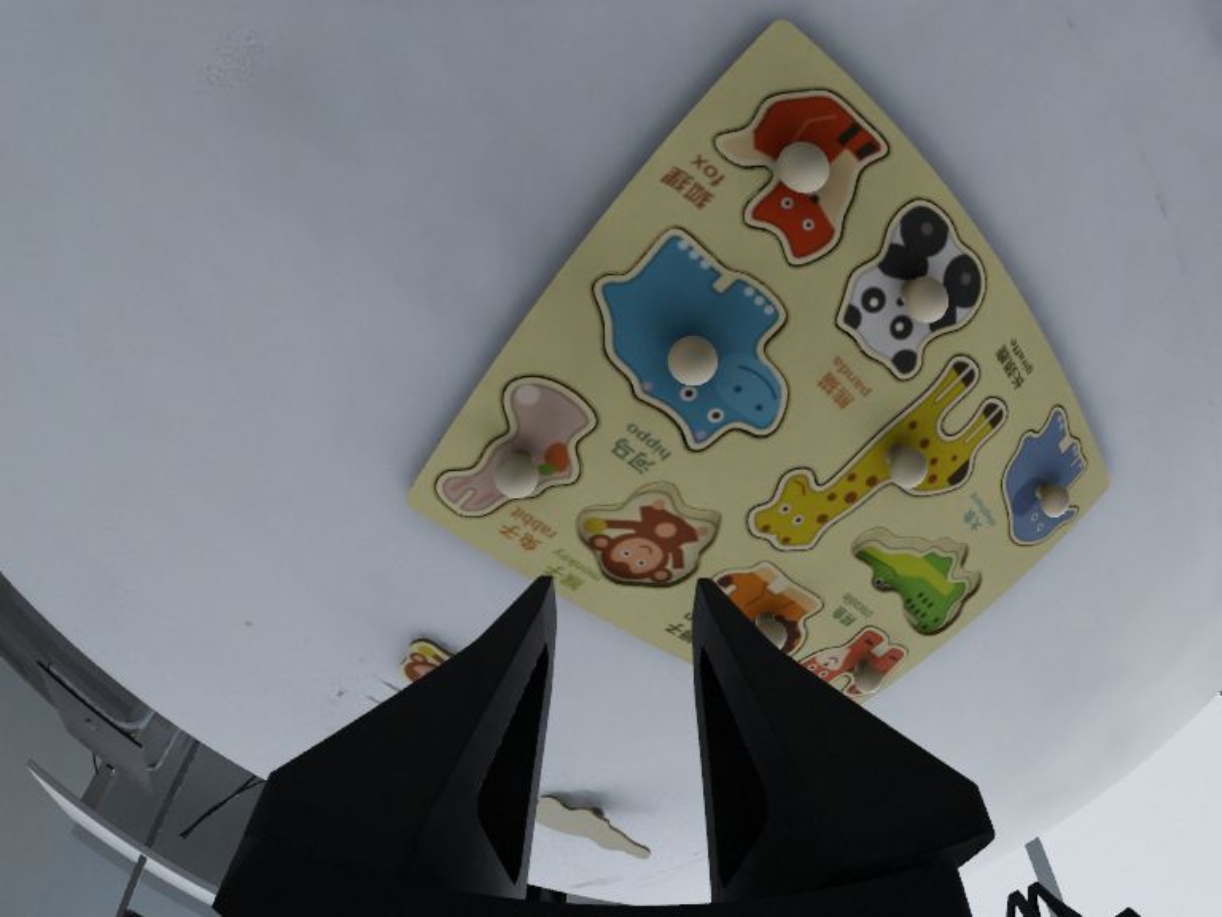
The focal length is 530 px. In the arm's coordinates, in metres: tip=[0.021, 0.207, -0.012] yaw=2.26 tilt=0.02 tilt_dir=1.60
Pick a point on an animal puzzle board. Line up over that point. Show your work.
Animal puzzle board: at (627, 559)
Going straight down, the gripper lands at: (622, 479)
Error right in the image: about 0.002 m
Error up in the image: about -0.034 m
Image right, in the arm's axes = (cos(yaw), sin(yaw)) = (cos(2.26), sin(2.26)) = (-0.636, 0.772)
Image up, in the arm's axes = (-sin(yaw), cos(yaw)) = (-0.772, -0.636)
Move = error right * image right + error up * image up = 0.002 * (-0.636, 0.772) + (-0.034) * (-0.772, -0.636) = (0.025, 0.023) m
Target = tip + move = (0.021, 0.207) + (0.025, 0.023) = (0.046, 0.230) m
Length of the move = sqrt(0.025^2 + 0.023^2) = 0.034 m
Lined up already (within 0.02 m)? 0.034 >= 0.02, so no
